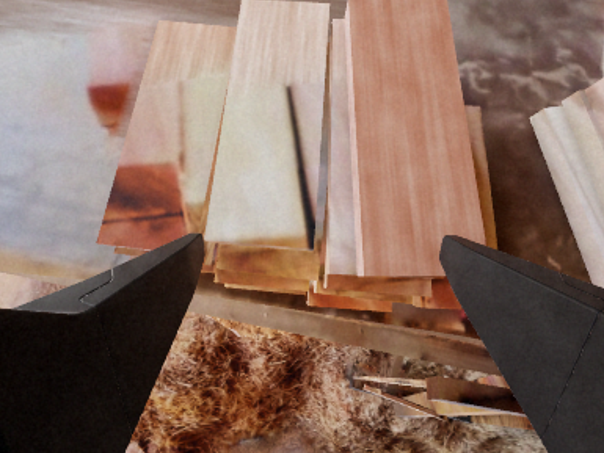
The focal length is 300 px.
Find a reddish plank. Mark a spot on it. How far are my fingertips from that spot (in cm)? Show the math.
Where the fingertips would meet: at (322, 248), depth ≈ 11.0 cm
Reddish plank: at (399, 177), depth ≈ 18.5 cm
Ahead = object depth - fingertip depth = 18.5 - 11.0 = 7.5 cm
Right of the fingertips ≈ 5.5 cm
Down from the fingertips ≈ -3.1 cm
Straight-line distance = √(ahead² + right² + down²) = √(7.5² + 5.5² + (-3.1)²) = 9.8 cm
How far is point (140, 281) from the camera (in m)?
0.070
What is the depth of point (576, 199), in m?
0.284
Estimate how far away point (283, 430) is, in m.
0.837
